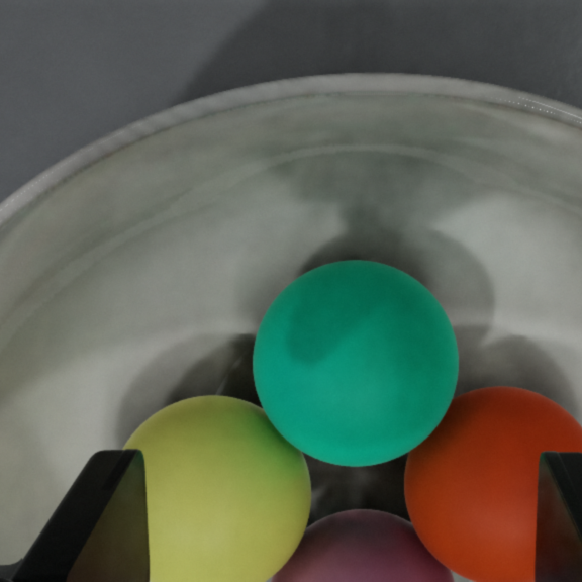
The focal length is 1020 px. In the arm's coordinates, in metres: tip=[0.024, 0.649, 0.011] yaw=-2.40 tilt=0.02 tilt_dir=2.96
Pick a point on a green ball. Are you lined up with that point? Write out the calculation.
Green ball: at (347, 333)
Where the gripper would land: (346, 410)
Gap right in the picture ≈ 0.000 m
Gap up in the picture ≈ 0.013 m
Picture right, in the arm's axes = (cos(yaw), sin(yaw)) = (cos(-2.40), sin(-2.40)) = (-0.737, -0.675)
Picture up, in the arm's axes = (-sin(yaw), cos(yaw)) = (0.675, -0.737)
Move = gap right × picture right + gap up × picture up = 0.000 × (-0.737, -0.675) + 0.013 × (0.675, -0.737) = (0.009, -0.010) m
Goal = tip + move = (0.024, 0.649) + (0.009, -0.010) = (0.033, 0.639) m
Distance to move = √(0.009² + (-0.010)²) = 0.013 m
Lined up (within 0.02 m)? 0.013 < 0.02, so yes
